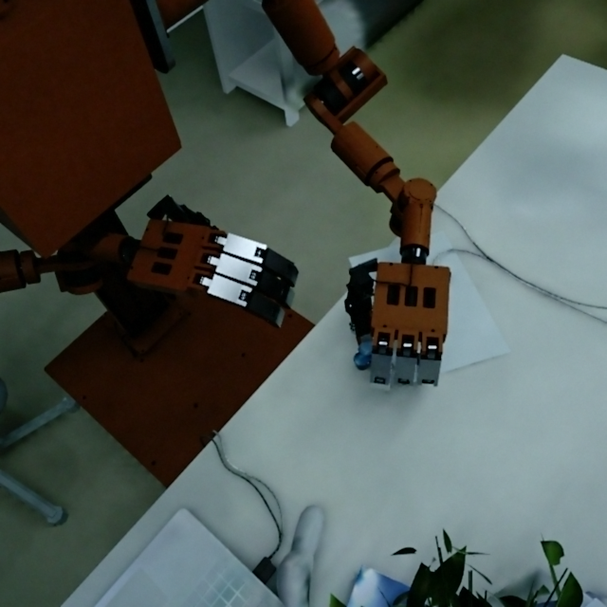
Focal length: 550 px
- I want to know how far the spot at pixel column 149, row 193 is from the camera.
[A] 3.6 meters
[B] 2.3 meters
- B
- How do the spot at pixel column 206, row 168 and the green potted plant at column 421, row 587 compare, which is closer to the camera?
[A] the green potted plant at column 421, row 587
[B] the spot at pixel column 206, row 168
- A
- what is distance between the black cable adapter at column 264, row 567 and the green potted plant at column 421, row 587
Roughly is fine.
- 0.3 meters
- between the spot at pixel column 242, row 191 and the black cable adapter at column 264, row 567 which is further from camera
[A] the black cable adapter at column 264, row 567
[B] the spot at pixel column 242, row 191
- B
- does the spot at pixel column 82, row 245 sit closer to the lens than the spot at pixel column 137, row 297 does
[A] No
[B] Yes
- B
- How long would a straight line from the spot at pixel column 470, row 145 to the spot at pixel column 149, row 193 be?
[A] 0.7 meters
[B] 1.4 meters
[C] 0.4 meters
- B
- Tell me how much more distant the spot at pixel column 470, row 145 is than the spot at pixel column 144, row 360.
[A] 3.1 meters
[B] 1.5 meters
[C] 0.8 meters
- C
